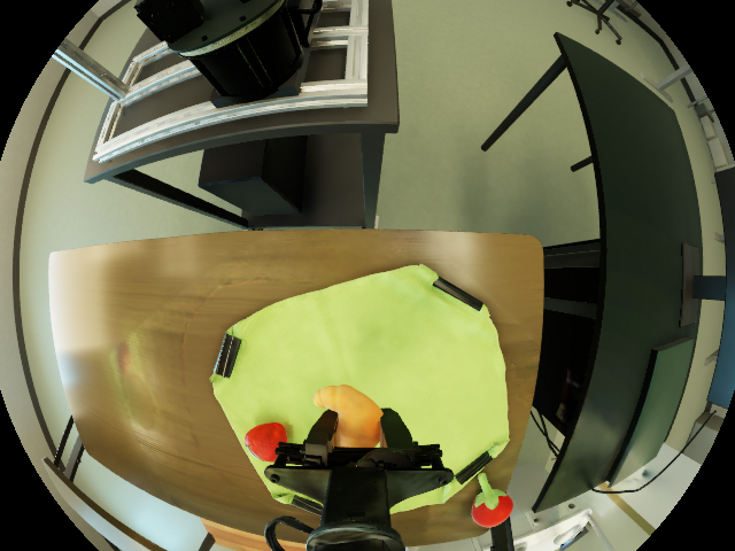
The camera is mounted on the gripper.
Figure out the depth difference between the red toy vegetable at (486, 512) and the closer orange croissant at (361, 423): 1.8 inches
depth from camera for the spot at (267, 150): 18.9 inches
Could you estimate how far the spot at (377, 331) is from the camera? 9.2 inches
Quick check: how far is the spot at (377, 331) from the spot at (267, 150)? 17.7 inches
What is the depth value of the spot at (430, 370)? 9.2 inches
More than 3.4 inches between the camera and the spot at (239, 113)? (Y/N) Y
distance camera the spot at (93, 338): 9.4 inches
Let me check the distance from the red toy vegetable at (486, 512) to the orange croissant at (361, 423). 9.2 inches
